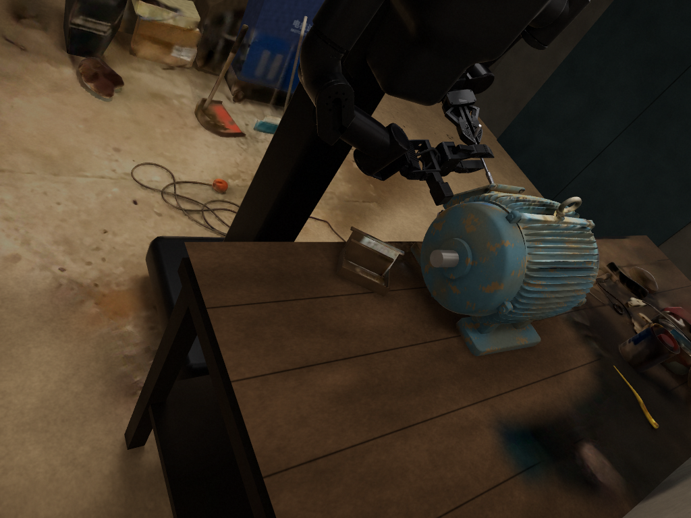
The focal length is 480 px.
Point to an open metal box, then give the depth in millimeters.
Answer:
(362,260), 1138 millimeters

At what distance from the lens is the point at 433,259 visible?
1043 millimetres

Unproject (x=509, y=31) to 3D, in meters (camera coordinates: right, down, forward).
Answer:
(0.329, -0.457, 0.966)

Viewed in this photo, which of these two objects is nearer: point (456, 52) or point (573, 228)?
point (456, 52)

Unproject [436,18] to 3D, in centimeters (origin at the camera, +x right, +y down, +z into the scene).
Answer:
(16.7, -44.3, 88.7)

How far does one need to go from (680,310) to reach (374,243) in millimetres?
1308

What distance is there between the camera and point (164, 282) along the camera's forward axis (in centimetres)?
162.4

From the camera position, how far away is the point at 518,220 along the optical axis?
1.02 metres

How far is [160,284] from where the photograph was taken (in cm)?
162.9

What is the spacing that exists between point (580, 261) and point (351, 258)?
525 millimetres

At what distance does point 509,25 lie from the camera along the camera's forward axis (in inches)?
37.52

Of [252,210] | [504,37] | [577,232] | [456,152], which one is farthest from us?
[252,210]

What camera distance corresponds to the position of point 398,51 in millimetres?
989

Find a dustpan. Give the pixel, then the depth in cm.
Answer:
(216, 121), 276.1 cm

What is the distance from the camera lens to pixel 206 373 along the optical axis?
150.2 centimetres

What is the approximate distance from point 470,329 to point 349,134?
54.3cm

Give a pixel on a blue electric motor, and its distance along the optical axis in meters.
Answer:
(480, 257), 1.020 meters

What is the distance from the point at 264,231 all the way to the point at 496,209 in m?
0.75

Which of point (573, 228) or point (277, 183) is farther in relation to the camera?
point (277, 183)

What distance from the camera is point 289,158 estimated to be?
1366mm
